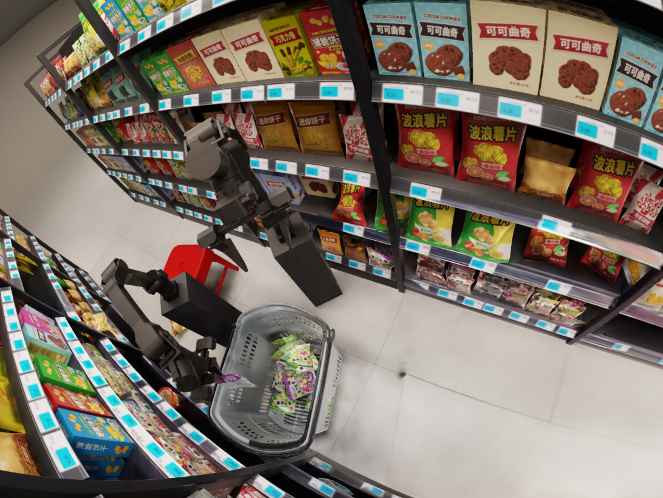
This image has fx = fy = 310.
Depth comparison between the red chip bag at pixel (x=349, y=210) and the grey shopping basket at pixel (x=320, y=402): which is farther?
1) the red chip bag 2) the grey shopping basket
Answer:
1) the red chip bag
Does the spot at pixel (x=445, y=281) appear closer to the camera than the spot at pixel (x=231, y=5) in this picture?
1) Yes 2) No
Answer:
2) No
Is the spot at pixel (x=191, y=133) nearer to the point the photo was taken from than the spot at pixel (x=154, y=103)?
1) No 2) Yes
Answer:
2) Yes
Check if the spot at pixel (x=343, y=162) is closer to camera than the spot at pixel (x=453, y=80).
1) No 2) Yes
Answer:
1) No
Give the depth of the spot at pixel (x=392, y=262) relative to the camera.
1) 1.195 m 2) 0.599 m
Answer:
1) 1.195 m
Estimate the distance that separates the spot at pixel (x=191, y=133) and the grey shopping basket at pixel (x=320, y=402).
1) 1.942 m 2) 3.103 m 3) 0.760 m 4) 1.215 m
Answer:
3) 0.760 m
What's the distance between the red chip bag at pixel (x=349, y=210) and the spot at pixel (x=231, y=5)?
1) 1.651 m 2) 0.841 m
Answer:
2) 0.841 m
